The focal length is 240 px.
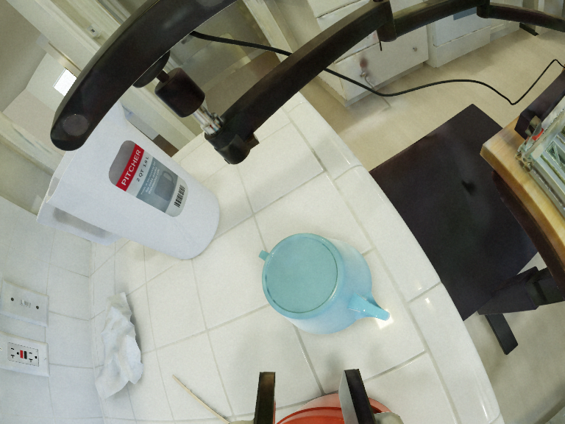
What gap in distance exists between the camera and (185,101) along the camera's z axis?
0.15m

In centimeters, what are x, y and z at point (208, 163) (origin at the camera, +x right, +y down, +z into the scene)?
(-12.4, -8.1, 39.2)

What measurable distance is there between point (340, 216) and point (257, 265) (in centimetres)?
10.8

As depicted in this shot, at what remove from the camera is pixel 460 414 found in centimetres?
11.9

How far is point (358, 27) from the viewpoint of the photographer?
18.6cm

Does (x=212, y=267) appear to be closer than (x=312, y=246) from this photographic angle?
No

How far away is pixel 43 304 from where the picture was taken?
29.6 centimetres

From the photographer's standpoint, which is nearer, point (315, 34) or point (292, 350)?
point (292, 350)

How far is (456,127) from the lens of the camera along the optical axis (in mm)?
807

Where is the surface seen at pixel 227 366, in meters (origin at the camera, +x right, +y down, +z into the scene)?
(-0.062, 0.176, 0.233)

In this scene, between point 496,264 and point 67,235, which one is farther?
point 496,264

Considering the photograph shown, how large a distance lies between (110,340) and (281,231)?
1.140 ft

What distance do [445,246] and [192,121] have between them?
5.924ft

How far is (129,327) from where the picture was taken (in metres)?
0.30

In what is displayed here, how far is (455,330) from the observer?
0.514ft

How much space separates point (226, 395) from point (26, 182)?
26.30 inches

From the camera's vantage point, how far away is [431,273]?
7.47 inches
